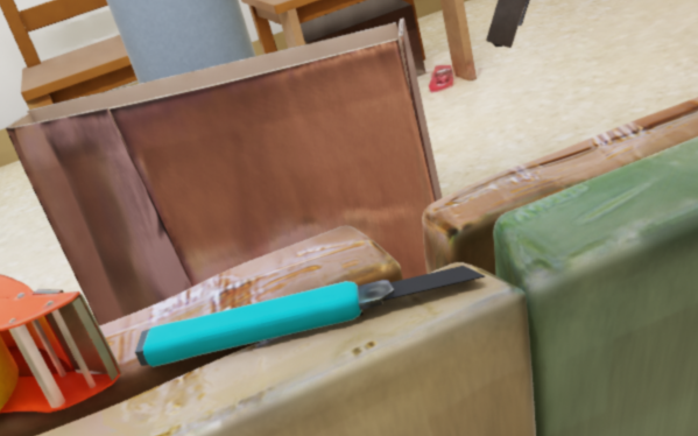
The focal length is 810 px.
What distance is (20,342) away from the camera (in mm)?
442

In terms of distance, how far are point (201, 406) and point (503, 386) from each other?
18.1cm

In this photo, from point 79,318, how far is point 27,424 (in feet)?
0.29

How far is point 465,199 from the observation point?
0.58 metres

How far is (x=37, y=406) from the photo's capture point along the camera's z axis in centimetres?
46.8

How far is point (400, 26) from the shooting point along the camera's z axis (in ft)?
2.81

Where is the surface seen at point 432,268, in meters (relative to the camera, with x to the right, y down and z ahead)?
(0.062, 0.039, 0.608)

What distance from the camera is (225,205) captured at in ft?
3.00

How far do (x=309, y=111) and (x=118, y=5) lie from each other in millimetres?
413

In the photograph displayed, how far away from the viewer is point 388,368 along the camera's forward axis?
44.0 centimetres

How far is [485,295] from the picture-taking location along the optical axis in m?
0.46

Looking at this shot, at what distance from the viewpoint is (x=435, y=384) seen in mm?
454

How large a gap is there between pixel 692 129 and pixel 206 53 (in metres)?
0.70

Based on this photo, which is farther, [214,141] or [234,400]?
[214,141]

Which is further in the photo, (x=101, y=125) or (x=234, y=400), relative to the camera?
(x=101, y=125)

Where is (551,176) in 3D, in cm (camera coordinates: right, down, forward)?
(14.5, -2.9, 59.0)

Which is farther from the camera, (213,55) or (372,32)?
(213,55)
